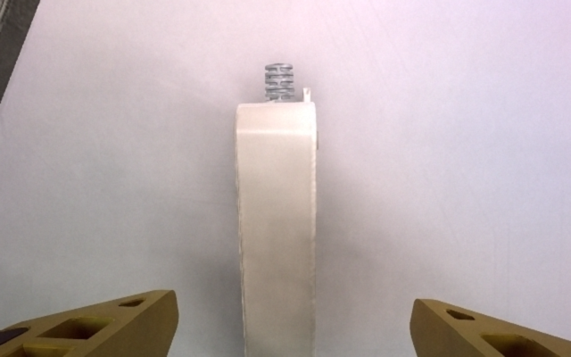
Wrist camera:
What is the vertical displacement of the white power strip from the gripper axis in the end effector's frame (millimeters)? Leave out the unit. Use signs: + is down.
-25
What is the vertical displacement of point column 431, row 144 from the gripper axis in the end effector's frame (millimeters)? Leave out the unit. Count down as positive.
-33
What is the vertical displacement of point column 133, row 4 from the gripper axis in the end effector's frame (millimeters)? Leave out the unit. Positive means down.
-104
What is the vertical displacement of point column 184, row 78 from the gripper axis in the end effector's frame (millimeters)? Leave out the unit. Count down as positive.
-68
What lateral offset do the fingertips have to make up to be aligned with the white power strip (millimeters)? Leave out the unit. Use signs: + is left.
+4
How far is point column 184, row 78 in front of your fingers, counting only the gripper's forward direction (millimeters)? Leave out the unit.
93
